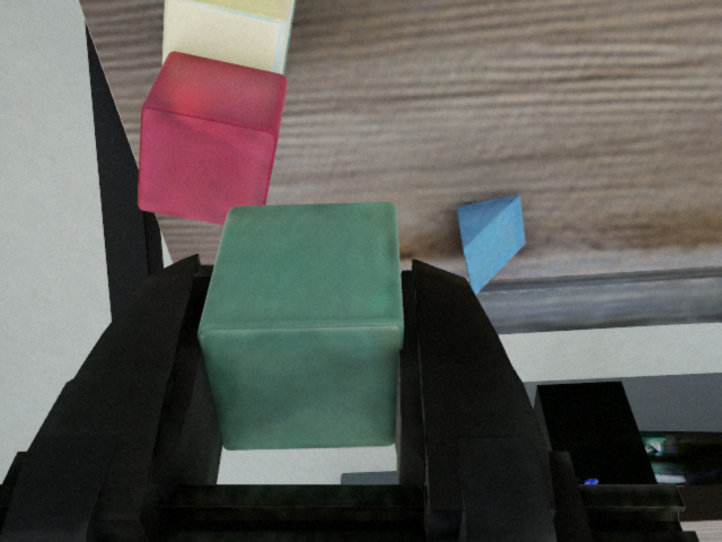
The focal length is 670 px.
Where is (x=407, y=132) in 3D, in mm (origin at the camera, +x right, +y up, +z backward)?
(20, 58, -283)

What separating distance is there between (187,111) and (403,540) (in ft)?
0.34

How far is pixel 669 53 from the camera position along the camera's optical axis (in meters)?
0.26

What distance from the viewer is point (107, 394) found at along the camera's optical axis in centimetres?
8.9

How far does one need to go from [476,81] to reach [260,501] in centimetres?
21.8

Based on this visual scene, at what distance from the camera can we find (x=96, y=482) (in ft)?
0.26

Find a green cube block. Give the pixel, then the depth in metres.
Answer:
(287, 366), 0.100 metres

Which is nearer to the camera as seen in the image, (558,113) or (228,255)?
(228,255)

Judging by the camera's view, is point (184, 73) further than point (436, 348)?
Yes

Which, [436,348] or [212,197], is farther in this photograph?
[212,197]

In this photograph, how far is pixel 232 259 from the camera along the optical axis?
106mm

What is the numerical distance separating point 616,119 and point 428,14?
91 mm

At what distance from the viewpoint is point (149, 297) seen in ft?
0.34

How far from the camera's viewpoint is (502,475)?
0.08 metres

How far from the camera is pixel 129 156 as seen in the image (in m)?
0.30

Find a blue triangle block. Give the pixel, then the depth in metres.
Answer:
[482,247], 0.294 metres

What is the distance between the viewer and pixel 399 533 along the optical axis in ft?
0.27

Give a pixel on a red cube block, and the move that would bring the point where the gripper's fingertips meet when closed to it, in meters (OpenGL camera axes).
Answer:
(193, 122), offset (-0.028, 0.039, -0.027)

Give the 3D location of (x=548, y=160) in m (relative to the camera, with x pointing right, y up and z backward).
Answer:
(0.081, 0.048, -0.292)

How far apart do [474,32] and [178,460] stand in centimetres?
21.4
